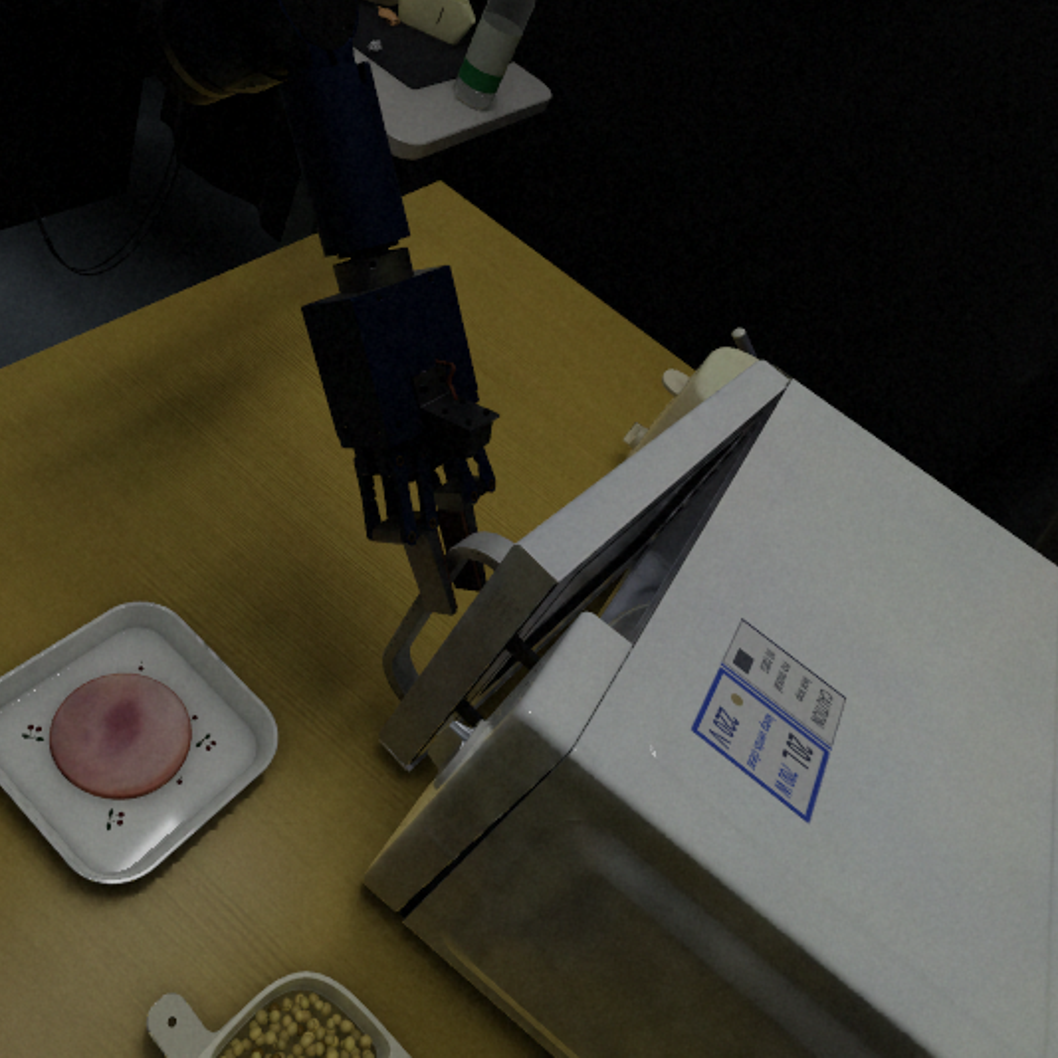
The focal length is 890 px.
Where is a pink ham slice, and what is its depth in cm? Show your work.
Pixel: (104, 728)
Opposite edges: (50, 737), (192, 737)
Size in pixels = 192 - 50 = 142 px
Actual size ≈ 8.5 cm
Depth = focal length × actual size / size in pixels = 890 × 8.5 / 142 = 53.3 cm
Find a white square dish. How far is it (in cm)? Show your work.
Pixel: (84, 833)
Opposite edges: (27, 816), (211, 651)
Size in pixels = √((211 - 27)² + (816 - 651)²) = 247 px
Actual size ≈ 14.9 cm
Depth = focal length × actual size / size in pixels = 890 × 14.9 / 247 = 53.7 cm
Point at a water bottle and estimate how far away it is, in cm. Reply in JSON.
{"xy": [476, 78], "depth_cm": 125.2}
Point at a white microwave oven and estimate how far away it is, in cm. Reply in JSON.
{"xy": [769, 696], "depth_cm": 45.7}
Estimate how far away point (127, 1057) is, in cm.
47.0
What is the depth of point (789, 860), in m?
0.396
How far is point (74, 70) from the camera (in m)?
1.717
